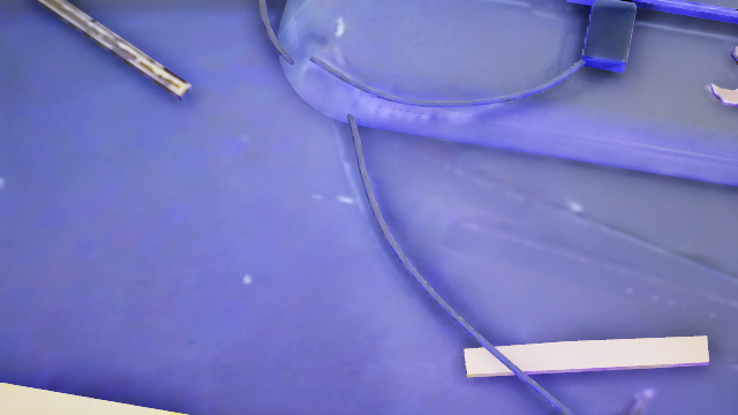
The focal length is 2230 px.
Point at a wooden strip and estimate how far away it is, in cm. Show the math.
Location: (676, 346)
Opposite edges: (509, 359), (707, 349)
Size in the image = √((707 − 509)² + (359 − 349)²) = 198 px
Physical size ≈ 7.2 cm
Distance from the camera = focal length × physical size ÷ size in the image = 2230 × 7.2 ÷ 198 = 81.1 cm
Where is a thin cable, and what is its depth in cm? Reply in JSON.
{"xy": [567, 74], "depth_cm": 84.3}
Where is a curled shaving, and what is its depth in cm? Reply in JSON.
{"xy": [722, 97], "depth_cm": 84.1}
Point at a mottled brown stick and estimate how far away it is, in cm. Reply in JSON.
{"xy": [167, 77], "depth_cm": 86.7}
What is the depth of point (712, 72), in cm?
85.0
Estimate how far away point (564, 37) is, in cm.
85.8
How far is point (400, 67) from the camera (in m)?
0.85
